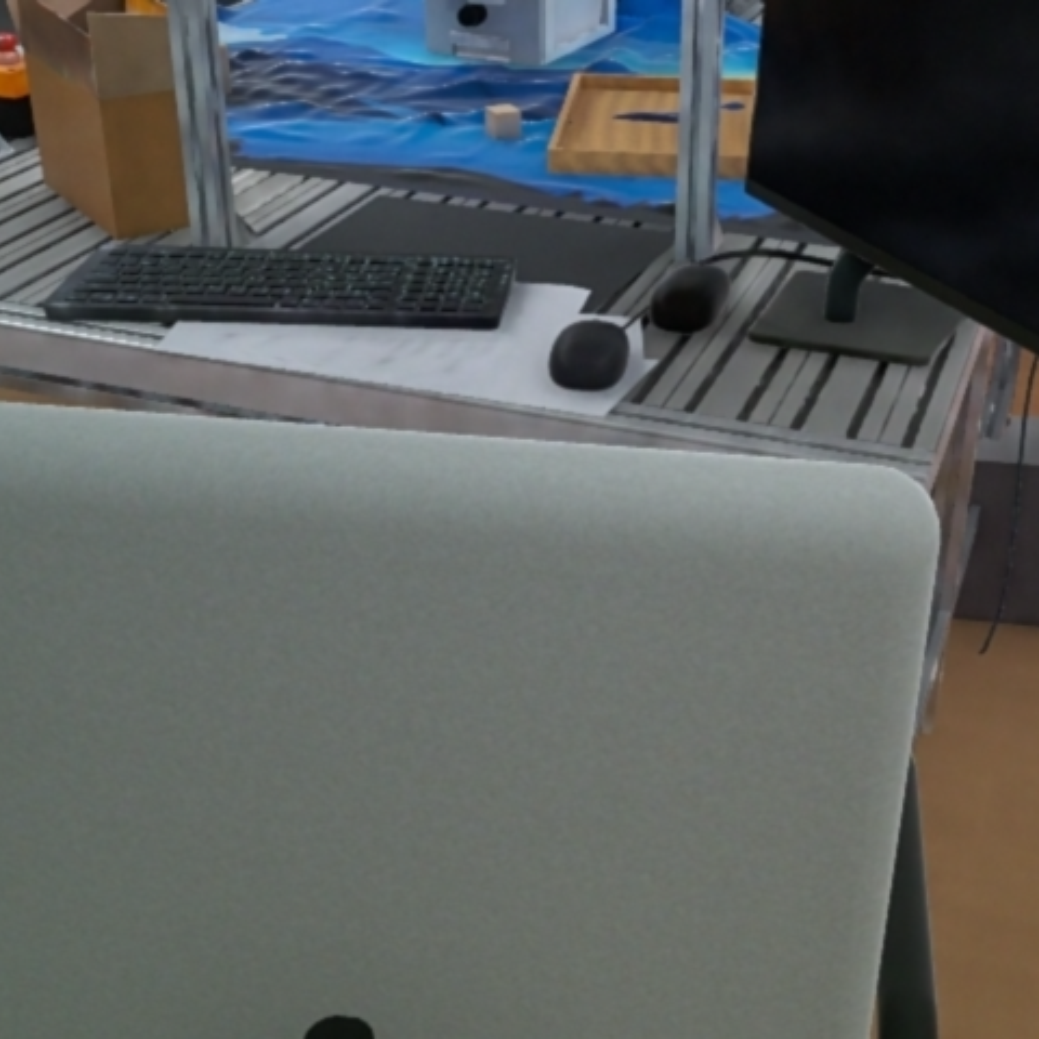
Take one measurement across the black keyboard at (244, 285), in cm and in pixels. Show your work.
True size ≈ 37.3 cm
Endpoints: (62, 281), (510, 292)
Size in the image = √((510 − 62)² + (292 − 281)²) = 448 px
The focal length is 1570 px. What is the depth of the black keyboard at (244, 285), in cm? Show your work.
Distance from the camera = focal length × true size / size in the image = 1570 × 37.3 / 448 = 130.7 cm
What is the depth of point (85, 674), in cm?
63.1
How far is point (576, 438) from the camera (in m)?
1.14
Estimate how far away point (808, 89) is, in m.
1.24
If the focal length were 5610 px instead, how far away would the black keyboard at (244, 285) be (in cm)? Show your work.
Distance from the camera = focal length × true size / size in the image = 5610 × 37.3 / 448 = 467.1 cm
